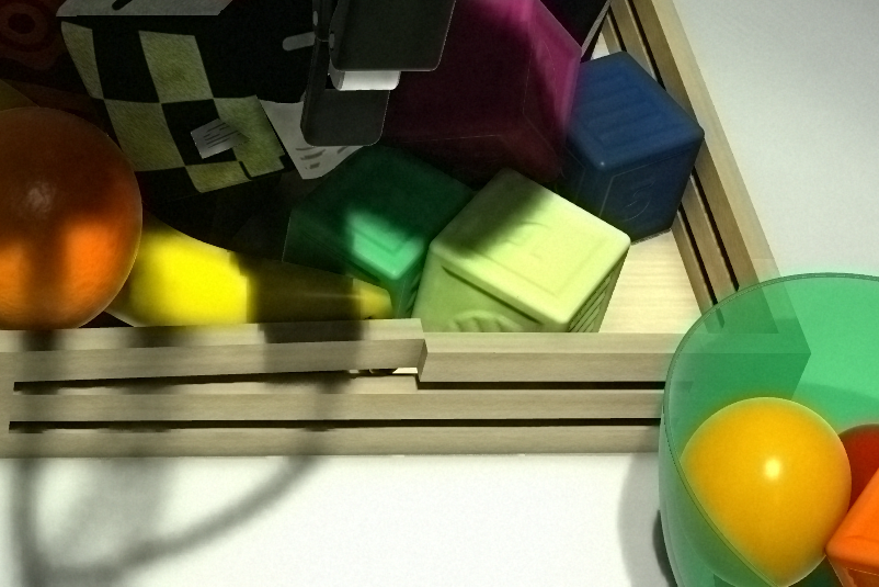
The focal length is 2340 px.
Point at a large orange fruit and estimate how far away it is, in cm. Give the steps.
Position in the image: (29, 257)
Edge pixels: (27, 107), (27, 329)
Span in the image = 329 - 107 = 222 px
Actual span ≈ 6.9 cm
Distance = focal length · actual span / span in the image = 2340 · 6.9 / 222 = 72.7 cm
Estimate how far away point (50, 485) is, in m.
0.74
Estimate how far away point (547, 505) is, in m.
0.78
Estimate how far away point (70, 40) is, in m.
0.78
